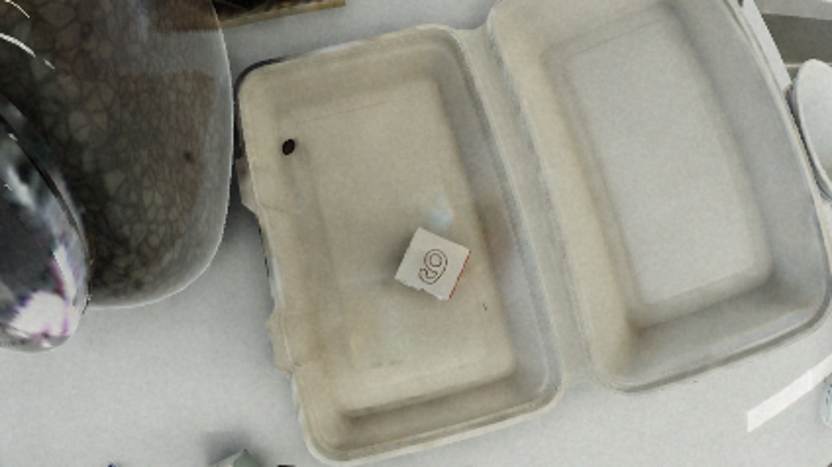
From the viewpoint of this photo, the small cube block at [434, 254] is 22.1 cm away.
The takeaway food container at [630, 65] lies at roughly 24.4 cm from the camera.
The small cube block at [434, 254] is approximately 3.0 cm in width.
